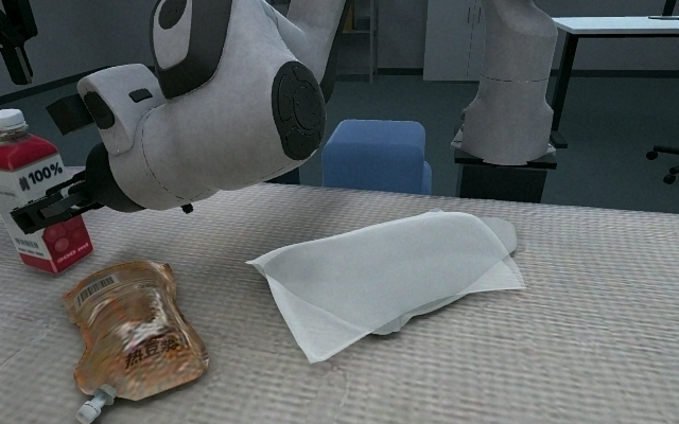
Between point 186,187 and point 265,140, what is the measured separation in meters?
0.10

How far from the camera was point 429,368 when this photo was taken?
1.225 feet

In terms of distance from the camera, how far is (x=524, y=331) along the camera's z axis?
1.340 feet

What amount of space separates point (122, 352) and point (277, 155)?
0.22 m

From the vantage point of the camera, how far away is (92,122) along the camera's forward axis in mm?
357

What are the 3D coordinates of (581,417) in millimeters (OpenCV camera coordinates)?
(187, 158, 329)

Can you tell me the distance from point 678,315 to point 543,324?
13.6 centimetres

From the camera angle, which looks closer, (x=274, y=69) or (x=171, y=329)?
(x=274, y=69)

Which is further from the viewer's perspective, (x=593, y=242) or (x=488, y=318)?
(x=593, y=242)

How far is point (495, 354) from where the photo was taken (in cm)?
38.5

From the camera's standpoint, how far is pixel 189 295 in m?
0.47

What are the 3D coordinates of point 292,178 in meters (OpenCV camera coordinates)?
(-0.106, -0.075, 0.962)

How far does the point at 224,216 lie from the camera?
0.62m

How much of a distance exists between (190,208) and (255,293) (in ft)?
0.40

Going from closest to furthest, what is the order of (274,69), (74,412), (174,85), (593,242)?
(274,69) < (174,85) < (74,412) < (593,242)

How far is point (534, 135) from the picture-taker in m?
0.74

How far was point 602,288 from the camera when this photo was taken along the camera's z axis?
459 mm
